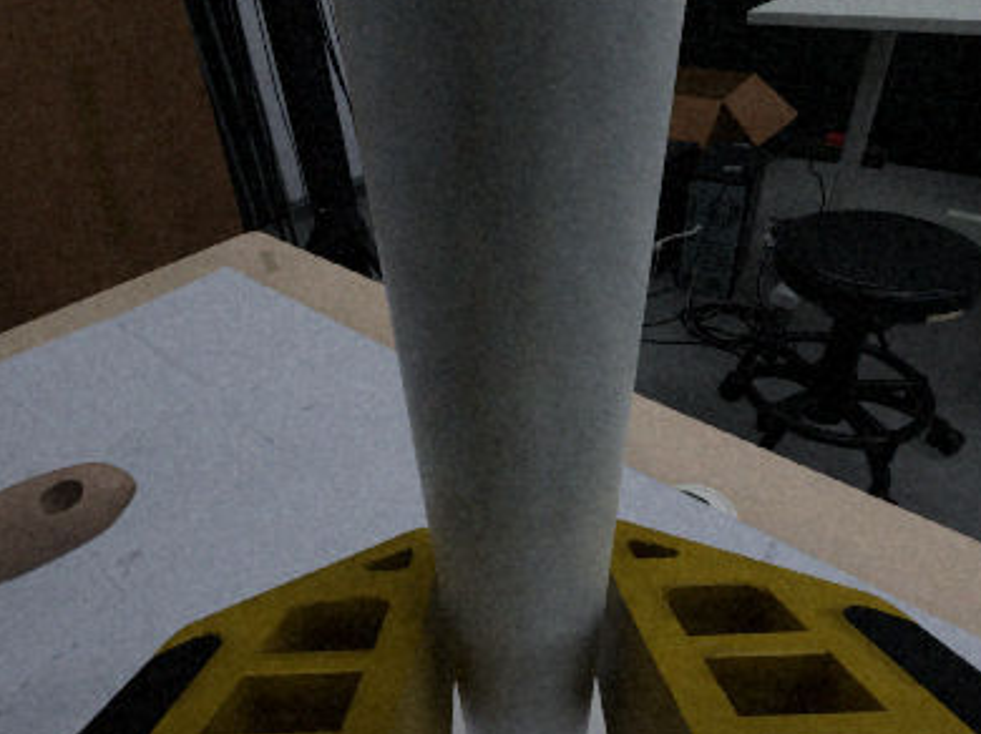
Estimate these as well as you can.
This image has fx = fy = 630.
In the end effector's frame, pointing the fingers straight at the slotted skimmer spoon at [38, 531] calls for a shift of 12 cm left and 5 cm down.
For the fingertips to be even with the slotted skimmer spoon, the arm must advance 5 cm.
